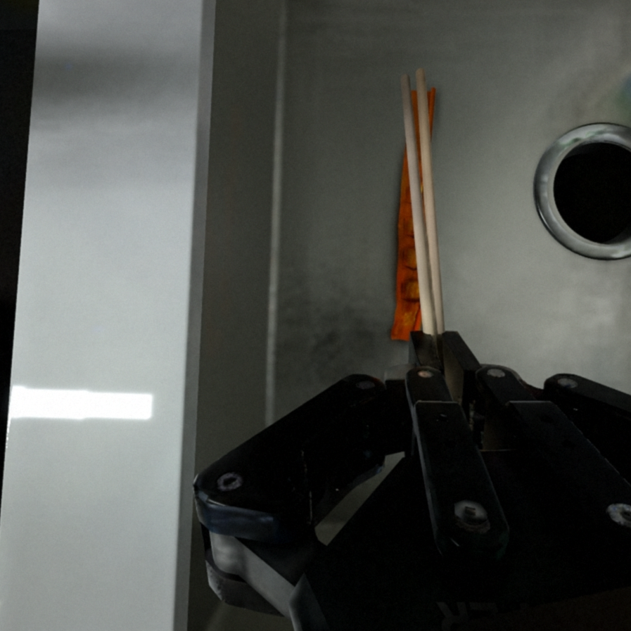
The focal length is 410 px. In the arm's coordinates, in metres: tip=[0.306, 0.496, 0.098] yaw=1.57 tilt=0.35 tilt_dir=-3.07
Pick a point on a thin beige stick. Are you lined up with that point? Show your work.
Thin beige stick: pixel (425, 141)
Where the gripper would land: (399, 337)
Gap right in the picture ≈ 0.002 m
Gap up in the picture ≈ 0.097 m
Picture right, in the arm's axes = (cos(yaw), sin(yaw)) = (cos(1.57), sin(1.57)) = (0.001, 1.000)
Picture up, in the arm's axes = (-sin(yaw), cos(yaw)) = (-1.000, 0.001)
Move = gap right · picture right + gap up · picture up = 0.002 · (0.001, 1.000) + 0.097 · (-1.000, 0.001) = (-0.097, 0.002) m
New position = tip + move = (0.306, 0.496) + (-0.097, 0.002) = (0.209, 0.498) m
Length of the move = √((-0.097)² + 0.002²) = 0.097 m
Lined up (within 0.02 m)? 0.097 ≥ 0.02, so no
